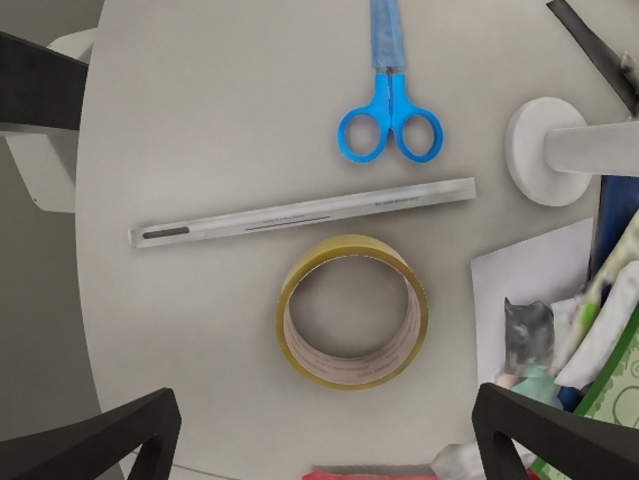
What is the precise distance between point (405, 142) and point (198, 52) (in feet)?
0.460

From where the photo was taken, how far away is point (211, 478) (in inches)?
9.71

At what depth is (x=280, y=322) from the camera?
18.1 centimetres

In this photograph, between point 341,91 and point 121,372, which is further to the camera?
point 121,372

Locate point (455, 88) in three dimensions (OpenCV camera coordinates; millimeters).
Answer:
(83, -92, 183)

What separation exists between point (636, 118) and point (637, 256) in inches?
4.27

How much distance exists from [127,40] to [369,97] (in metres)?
0.170

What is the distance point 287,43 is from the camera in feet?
0.594

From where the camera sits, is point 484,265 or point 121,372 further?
point 121,372

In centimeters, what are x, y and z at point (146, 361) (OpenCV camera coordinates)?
(-13.1, 9.2, 22.4)

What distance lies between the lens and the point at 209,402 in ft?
0.749

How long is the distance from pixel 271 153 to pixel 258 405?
17.5 centimetres

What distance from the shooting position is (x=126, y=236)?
0.207 meters

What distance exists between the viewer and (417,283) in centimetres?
17.5

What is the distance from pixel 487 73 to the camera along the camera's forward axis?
0.180 m

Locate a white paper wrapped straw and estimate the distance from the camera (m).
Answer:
(161,232), 0.194 m

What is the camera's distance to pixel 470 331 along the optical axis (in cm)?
21.1

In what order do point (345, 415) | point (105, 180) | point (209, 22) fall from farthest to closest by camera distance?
point (345, 415), point (105, 180), point (209, 22)
